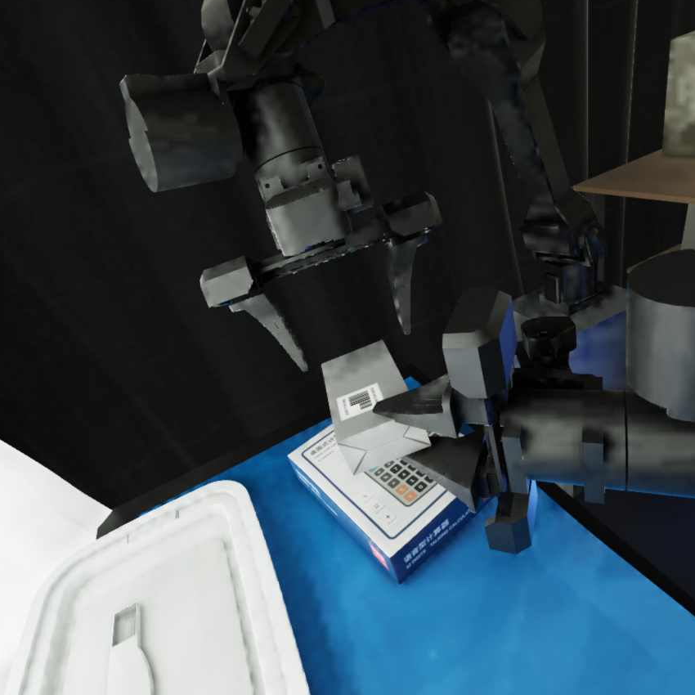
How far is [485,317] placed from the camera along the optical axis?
0.764 ft

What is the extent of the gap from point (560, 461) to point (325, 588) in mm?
237

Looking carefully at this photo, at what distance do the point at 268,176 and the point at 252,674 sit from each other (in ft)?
1.218

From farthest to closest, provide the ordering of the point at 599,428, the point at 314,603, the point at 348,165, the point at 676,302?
the point at 314,603 > the point at 348,165 > the point at 599,428 > the point at 676,302

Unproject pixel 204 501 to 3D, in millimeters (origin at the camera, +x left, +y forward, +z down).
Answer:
(158, 487, 172)

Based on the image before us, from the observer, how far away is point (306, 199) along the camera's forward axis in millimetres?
270

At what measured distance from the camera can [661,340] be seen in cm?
19.1

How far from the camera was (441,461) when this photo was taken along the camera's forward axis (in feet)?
1.018

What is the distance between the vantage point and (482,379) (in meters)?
0.232

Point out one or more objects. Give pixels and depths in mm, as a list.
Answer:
- small box (348, 396): 350 mm

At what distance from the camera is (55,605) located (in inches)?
16.70

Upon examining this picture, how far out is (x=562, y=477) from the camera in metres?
0.251

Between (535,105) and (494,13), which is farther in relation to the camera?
(535,105)

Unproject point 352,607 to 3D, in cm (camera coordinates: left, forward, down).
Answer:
(-0.5, 35.3, 21.2)

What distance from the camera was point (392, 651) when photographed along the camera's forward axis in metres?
0.317

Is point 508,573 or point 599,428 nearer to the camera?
point 599,428

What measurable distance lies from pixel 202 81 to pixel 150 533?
16.89 inches

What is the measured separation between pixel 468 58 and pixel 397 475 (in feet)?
1.363
